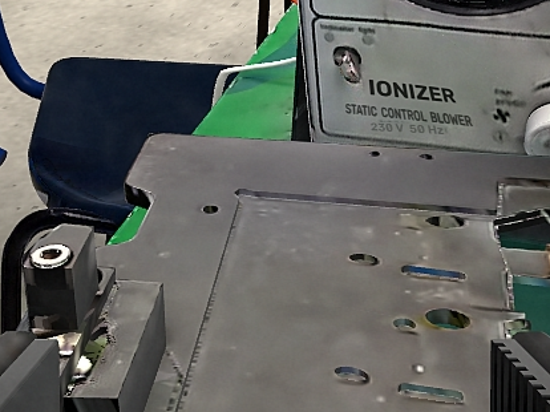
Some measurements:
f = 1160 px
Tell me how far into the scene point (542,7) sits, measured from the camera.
17.5 inches.
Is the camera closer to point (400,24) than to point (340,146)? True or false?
False.
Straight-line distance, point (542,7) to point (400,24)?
2.3 inches.
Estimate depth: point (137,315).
9.0 inches.
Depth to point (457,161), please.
12.8 inches.
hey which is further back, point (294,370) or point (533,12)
Point (533,12).
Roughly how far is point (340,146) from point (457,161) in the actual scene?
1.3 inches.
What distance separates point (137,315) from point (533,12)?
10.7 inches.
